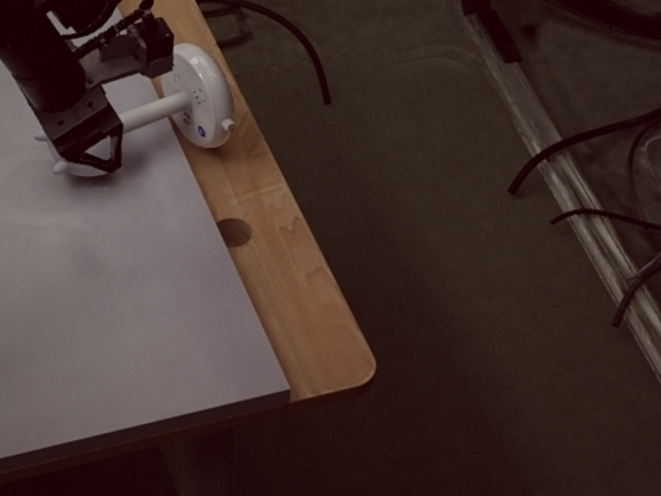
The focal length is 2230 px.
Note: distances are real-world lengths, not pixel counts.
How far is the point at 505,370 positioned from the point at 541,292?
0.532 feet

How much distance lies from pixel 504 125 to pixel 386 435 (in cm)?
65.5

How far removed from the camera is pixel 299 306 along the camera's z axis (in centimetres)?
234.3

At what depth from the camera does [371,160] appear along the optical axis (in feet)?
10.915

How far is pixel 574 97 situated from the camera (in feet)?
11.320

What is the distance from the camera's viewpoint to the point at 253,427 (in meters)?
2.945

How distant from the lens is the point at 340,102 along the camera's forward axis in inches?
134.57

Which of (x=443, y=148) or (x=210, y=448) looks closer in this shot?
(x=210, y=448)

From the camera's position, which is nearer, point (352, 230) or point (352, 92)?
point (352, 230)

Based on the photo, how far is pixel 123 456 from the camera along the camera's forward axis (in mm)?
2899

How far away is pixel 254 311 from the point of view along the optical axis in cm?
230.5

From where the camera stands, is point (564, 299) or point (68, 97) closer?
point (68, 97)

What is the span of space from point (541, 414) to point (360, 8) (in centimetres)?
88.8

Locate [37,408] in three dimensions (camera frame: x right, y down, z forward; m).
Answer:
(-0.289, 0.159, 2.199)

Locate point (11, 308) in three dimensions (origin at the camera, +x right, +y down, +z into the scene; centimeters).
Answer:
(-32.8, 6.2, 229.4)

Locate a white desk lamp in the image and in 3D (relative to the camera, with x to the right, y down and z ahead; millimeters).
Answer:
(207, 117), at (-135, -144, 2449)

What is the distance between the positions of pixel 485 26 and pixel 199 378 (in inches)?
54.88

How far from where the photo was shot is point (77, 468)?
2883 mm
